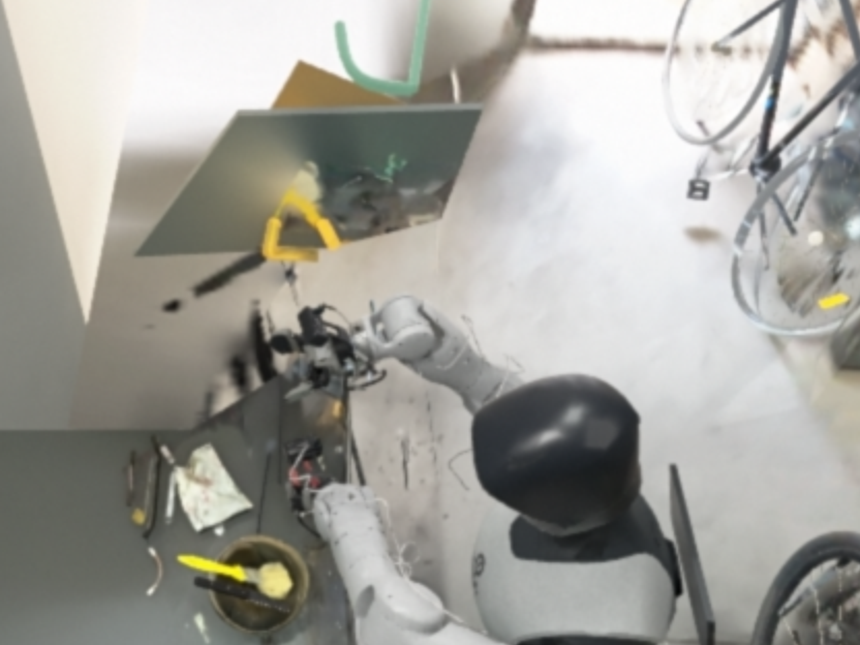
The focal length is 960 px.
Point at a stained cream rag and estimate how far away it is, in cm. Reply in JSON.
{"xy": [213, 493], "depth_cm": 185.6}
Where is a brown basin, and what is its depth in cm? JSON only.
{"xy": [257, 555], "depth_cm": 178.8}
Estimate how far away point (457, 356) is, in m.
1.70
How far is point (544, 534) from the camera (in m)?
1.36
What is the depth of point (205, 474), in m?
1.88
